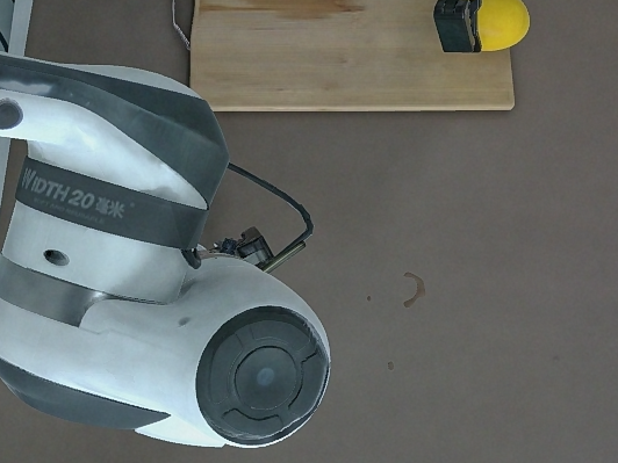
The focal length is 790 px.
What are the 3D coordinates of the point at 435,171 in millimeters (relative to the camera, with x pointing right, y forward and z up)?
(128, 807, 61)

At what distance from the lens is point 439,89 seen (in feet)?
2.66

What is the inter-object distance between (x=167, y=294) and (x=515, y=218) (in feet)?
1.59

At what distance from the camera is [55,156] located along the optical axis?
381mm

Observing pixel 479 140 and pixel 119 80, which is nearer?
pixel 119 80

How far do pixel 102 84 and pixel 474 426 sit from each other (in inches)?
20.61

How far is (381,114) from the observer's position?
816 millimetres

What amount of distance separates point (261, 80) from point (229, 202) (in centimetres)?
12.9

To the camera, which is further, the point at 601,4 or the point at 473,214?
the point at 601,4

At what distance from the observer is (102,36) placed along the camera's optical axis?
2.661 feet

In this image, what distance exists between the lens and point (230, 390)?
371 millimetres

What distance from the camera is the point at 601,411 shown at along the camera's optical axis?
76.4cm

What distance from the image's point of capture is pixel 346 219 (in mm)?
788

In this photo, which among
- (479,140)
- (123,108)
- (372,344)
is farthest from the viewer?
(479,140)

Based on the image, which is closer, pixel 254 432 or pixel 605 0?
pixel 254 432

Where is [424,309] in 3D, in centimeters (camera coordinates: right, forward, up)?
(11.2, 77.4, -7.6)

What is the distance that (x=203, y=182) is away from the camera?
0.41 metres

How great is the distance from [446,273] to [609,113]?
24.9cm

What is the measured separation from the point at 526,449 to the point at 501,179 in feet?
0.87

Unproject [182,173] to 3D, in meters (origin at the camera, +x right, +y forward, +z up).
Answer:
(-0.063, 0.393, 0.029)

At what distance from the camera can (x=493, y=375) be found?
764mm

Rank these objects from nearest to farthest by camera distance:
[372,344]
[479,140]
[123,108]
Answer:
[123,108] < [372,344] < [479,140]

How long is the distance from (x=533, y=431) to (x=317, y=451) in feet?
0.68
